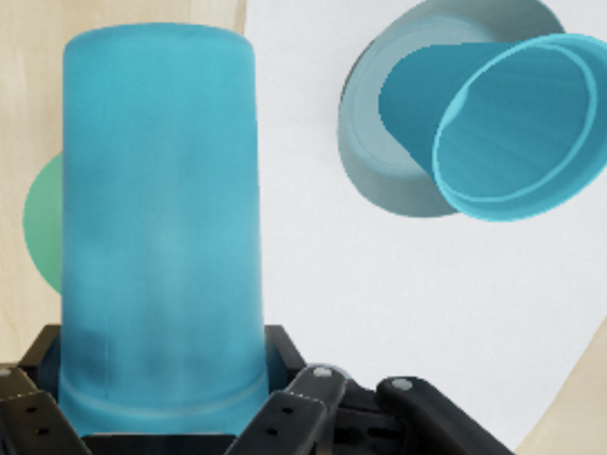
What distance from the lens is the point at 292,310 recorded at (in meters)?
0.396

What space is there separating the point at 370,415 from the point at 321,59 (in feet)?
0.829

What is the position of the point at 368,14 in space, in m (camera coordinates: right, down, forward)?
(0.030, -0.122, 0.325)

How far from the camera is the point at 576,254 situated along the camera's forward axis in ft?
1.377

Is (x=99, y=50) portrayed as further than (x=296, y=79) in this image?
No

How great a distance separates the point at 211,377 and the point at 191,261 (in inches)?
1.32

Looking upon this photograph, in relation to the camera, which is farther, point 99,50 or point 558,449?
point 558,449

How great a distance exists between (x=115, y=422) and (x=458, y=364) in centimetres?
37.5

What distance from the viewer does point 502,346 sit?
0.446 meters

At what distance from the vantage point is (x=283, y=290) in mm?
388

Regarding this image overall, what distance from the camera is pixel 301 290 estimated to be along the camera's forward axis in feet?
1.282

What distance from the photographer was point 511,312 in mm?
432

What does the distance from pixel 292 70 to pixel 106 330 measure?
244 mm

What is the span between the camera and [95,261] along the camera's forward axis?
118mm

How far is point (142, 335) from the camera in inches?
4.65

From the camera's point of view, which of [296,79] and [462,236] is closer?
[296,79]

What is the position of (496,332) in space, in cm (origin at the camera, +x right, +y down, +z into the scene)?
(14.5, 8.9, 43.8)
